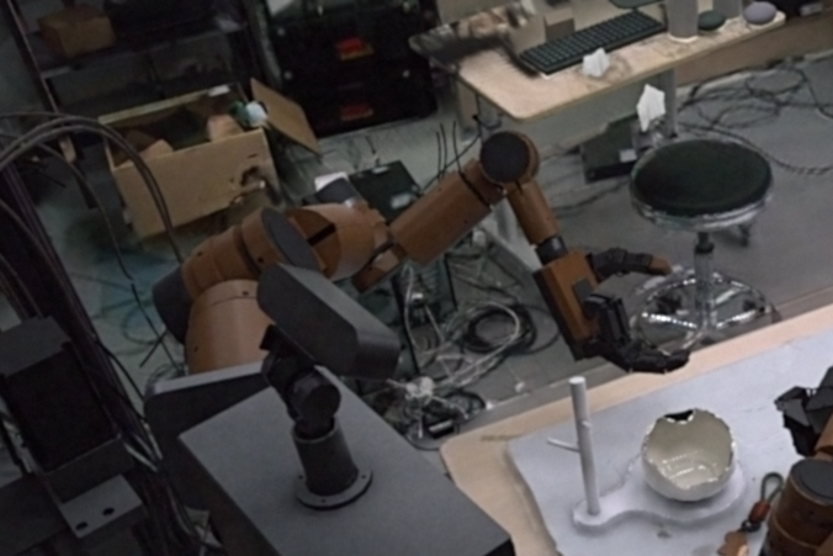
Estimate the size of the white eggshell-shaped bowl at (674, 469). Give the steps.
Physical size ≈ 13.7 cm
Edge pixels: (640, 467), (736, 444)
Apparent size = √((736 - 640)² + (467 - 444)²) = 99 px
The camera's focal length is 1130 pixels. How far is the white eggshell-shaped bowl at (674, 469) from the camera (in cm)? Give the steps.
Depth = focal length × physical size / apparent size = 1130 × 13.7 / 99 = 156.4 cm
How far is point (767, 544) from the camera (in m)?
1.206
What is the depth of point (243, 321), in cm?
129.7
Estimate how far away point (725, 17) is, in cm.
281.4
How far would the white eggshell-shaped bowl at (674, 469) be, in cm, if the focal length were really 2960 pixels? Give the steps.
Depth = focal length × physical size / apparent size = 2960 × 13.7 / 99 = 409.6 cm
